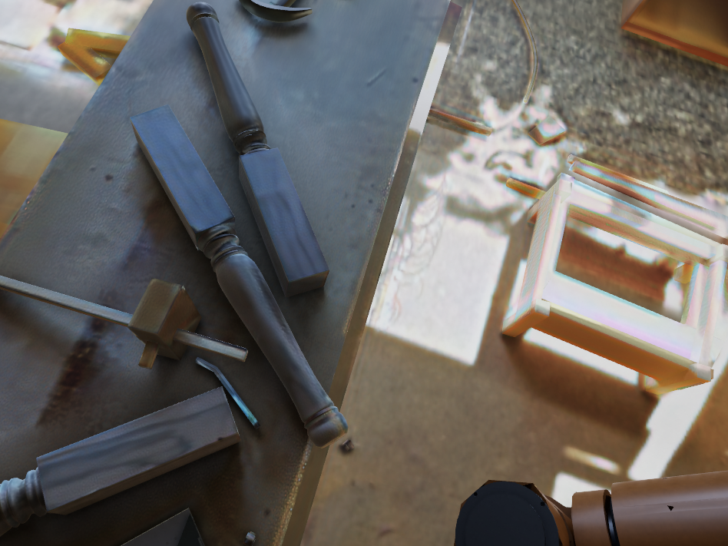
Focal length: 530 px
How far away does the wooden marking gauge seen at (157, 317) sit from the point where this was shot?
roughly 23.5 inches
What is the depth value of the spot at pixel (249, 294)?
roughly 26.7 inches
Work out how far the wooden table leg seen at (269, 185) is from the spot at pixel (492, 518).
roughly 19.5 inches
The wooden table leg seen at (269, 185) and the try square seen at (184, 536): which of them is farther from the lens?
the wooden table leg
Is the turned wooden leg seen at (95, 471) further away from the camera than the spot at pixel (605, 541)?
yes
